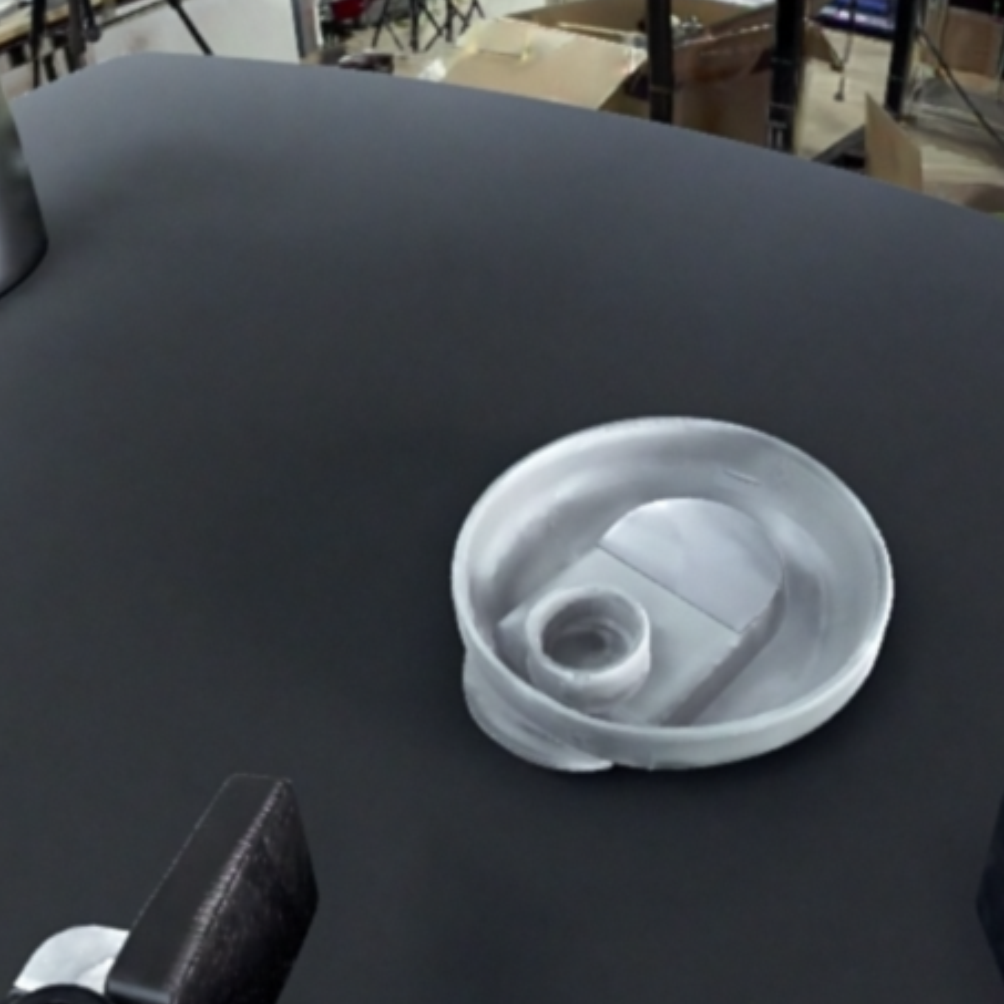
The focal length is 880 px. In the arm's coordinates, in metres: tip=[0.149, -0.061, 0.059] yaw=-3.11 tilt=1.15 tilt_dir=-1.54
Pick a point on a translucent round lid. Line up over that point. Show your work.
Translucent round lid: pixel (595, 599)
Going straight down, the gripper lands at: (639, 898)
Gap right in the image: about -0.008 m
Gap up in the image: about 0.052 m
Image right, in the arm's axes = (cos(yaw), sin(yaw)) = (cos(-3.11), sin(-3.11)) = (-1.000, -0.032)
Image up, in the arm's axes = (-sin(yaw), cos(yaw)) = (0.032, -1.000)
Move = gap right * image right + gap up * image up = -0.008 * (-1.000, -0.032) + 0.052 * (0.032, -1.000) = (0.010, -0.052) m
Goal = tip + move = (0.149, -0.061) + (0.010, -0.052) = (0.159, -0.113) m
Length of the move = sqrt(0.010^2 + (-0.052)^2) = 0.053 m
Lined up before moving (within 0.02 m)? 0.053 >= 0.02, so no
